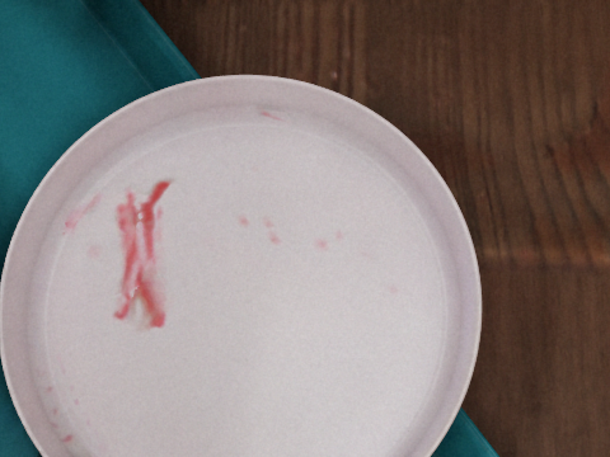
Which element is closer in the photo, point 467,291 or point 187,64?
point 467,291

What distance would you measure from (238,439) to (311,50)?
0.172 m

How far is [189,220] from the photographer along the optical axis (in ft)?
2.424

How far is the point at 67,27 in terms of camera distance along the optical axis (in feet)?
2.565

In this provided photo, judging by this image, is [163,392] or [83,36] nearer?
[163,392]

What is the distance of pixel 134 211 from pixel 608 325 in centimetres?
19.5

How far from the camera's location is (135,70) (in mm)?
777

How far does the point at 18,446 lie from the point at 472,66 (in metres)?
0.244

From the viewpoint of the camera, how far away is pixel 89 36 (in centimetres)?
78.1

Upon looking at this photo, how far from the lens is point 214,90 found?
0.737m

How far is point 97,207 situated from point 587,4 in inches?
8.95

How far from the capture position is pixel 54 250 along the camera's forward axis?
0.740 metres

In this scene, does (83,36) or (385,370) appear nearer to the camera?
(385,370)

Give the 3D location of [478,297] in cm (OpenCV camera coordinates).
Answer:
(6.5, 2.6, 70.4)

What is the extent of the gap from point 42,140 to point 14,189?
0.078 ft

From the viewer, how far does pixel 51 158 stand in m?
0.763

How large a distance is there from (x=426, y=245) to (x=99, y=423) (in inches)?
5.64

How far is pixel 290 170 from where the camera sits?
0.741 meters

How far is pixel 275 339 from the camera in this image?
2.378 ft

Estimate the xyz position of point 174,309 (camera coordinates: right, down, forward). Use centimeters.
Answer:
(-5.1, 3.1, 73.1)

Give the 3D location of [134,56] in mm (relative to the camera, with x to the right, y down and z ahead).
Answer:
(-70, -71, 776)
